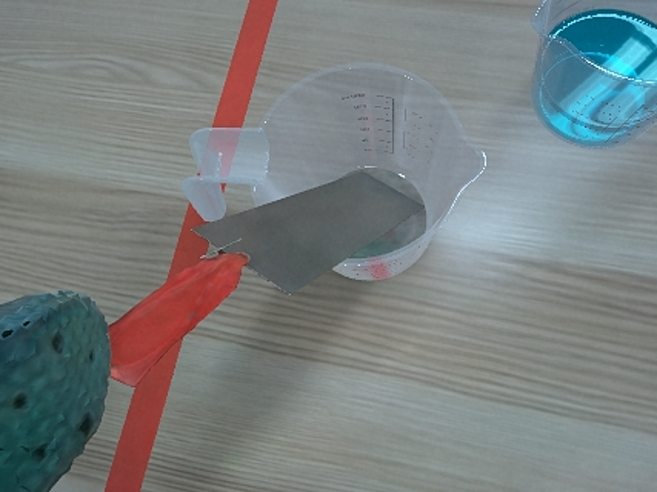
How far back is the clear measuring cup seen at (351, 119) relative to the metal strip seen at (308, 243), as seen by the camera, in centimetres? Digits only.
6.3
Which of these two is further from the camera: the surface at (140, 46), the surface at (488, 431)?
surface at (140, 46)
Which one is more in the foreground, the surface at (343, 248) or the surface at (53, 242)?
surface at (343, 248)
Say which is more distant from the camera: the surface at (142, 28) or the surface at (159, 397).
surface at (142, 28)
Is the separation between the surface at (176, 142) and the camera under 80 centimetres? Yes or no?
Yes
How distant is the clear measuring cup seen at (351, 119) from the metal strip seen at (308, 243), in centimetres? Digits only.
9.3
